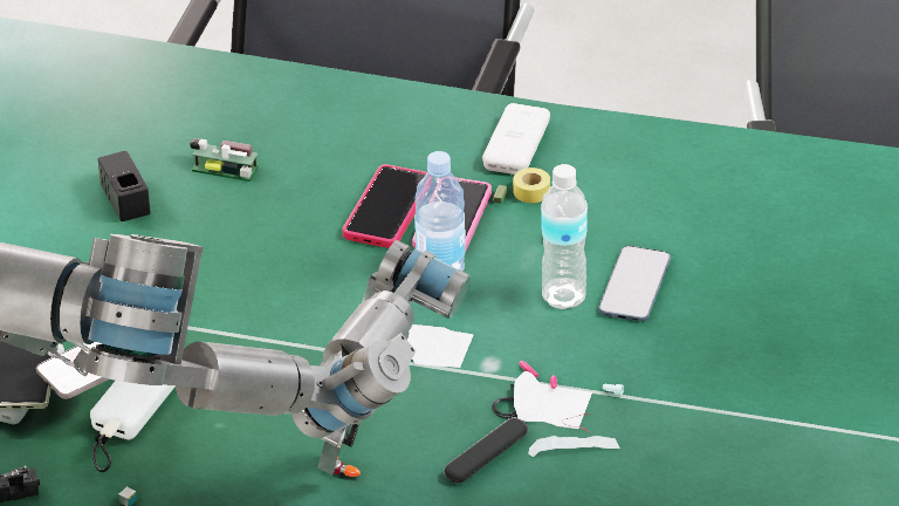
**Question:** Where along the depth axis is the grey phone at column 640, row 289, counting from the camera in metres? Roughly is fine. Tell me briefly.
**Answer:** I'd estimate 4.6 meters.

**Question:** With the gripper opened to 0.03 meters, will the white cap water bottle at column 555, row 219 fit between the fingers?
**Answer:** no

